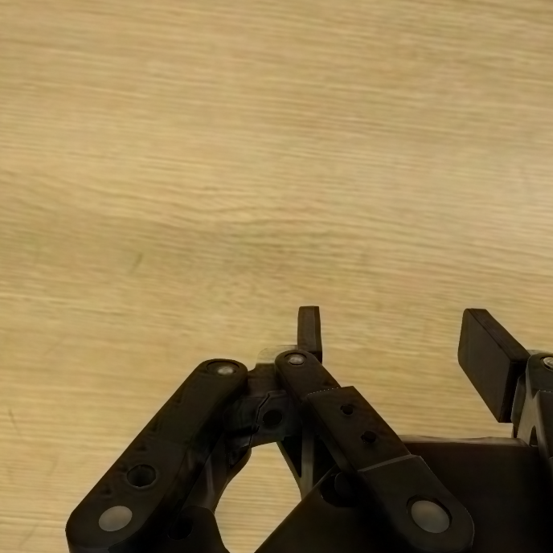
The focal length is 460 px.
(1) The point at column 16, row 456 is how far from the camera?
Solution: 30 centimetres, roughly.
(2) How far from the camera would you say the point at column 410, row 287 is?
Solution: 27 centimetres.
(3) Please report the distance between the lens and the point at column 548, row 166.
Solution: 26 centimetres, roughly.
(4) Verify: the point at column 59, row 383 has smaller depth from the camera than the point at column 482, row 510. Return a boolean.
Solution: False
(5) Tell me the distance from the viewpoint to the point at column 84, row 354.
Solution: The depth is 28 centimetres.
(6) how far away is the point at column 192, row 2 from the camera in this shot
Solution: Looks like 23 centimetres.
